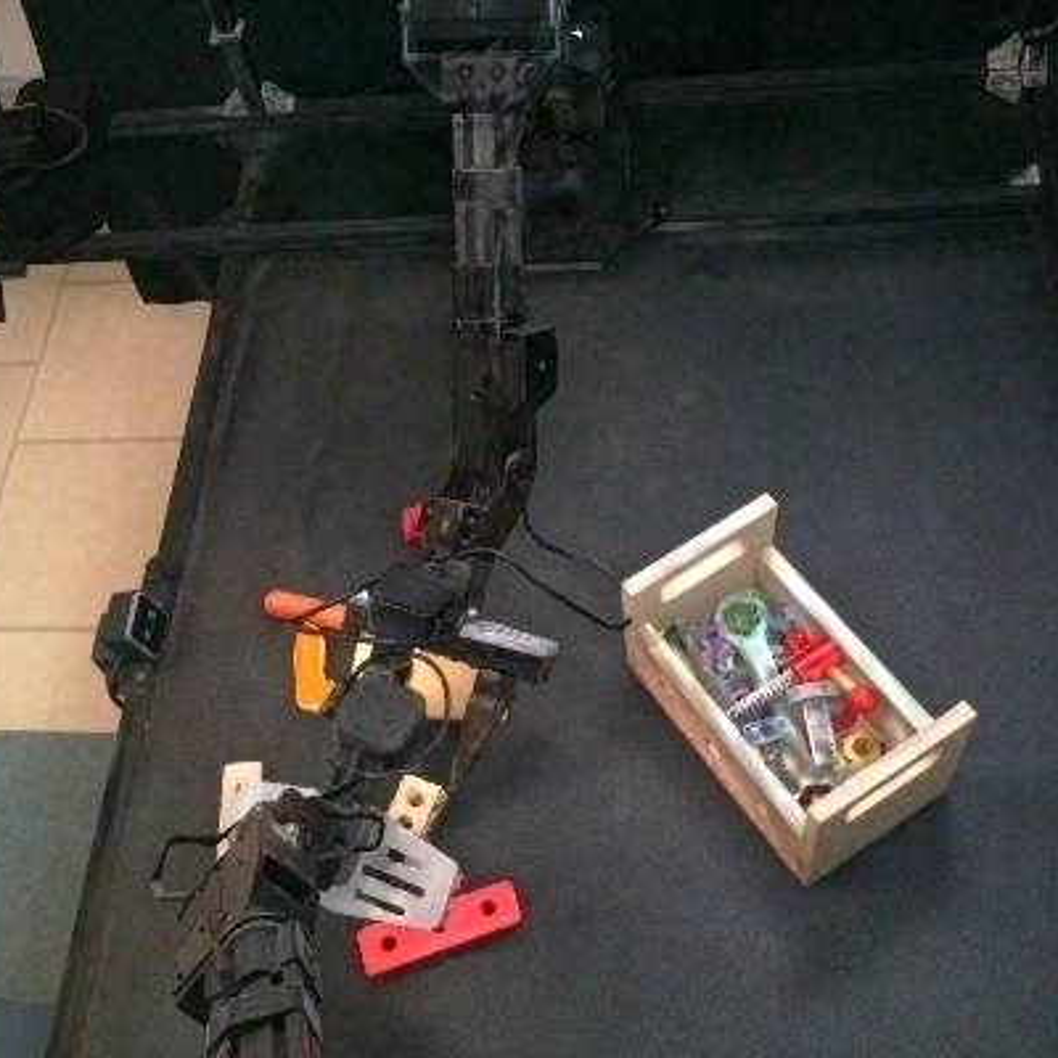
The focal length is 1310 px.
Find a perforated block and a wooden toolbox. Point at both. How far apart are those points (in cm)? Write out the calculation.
Perforated block: at (461, 908), depth ≈ 89.9 cm
Wooden toolbox: at (720, 551), depth ≈ 92.6 cm
Offset across the image ≈ 30.5 cm
Depth offset = 92.6 − 89.9 = 2.7 cm
Straight-line distance = √(offset across the image² + depth offset²) = √(30.5² + 2.7²) = 30.6 cm
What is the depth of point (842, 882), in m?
0.883
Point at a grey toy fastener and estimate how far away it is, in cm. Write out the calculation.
Pixel: (800, 699)
Opposite edges: (813, 682), (813, 755)
Span in pixels = 755 − 682 = 73 px
Physical span ≈ 4.9 cm
Depth = focal length × physical span ÷ span in pixels = 1310 × 4.9 ÷ 73 = 87.9 cm
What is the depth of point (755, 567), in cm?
95.3
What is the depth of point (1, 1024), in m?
1.172
